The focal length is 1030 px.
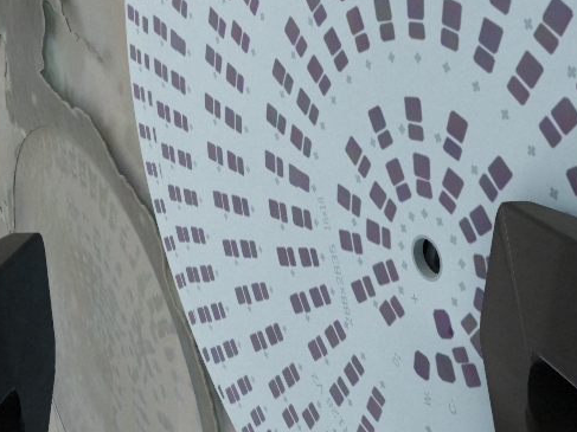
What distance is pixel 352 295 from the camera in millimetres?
118

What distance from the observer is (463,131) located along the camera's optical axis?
3.72 inches

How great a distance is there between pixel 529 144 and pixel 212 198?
0.06 metres

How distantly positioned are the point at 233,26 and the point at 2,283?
6.3 centimetres

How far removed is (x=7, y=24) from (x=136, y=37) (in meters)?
0.12

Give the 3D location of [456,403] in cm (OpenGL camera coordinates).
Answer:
(1.7, -1.9, -10.6)

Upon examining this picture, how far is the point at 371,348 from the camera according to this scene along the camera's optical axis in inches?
4.64

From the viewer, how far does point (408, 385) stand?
0.371ft

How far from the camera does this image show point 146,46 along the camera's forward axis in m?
0.16

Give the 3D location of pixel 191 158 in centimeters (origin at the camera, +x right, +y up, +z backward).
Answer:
(-1.4, 0.8, -14.7)

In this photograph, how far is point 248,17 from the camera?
12.3cm

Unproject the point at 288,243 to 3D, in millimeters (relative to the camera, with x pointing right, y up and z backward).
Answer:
(0, -3, -128)

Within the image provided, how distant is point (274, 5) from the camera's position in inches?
4.61

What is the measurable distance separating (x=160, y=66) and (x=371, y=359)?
0.183 ft

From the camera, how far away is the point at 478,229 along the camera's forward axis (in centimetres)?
9.6

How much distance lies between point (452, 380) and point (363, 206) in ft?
0.07

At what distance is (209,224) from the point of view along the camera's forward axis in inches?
5.81
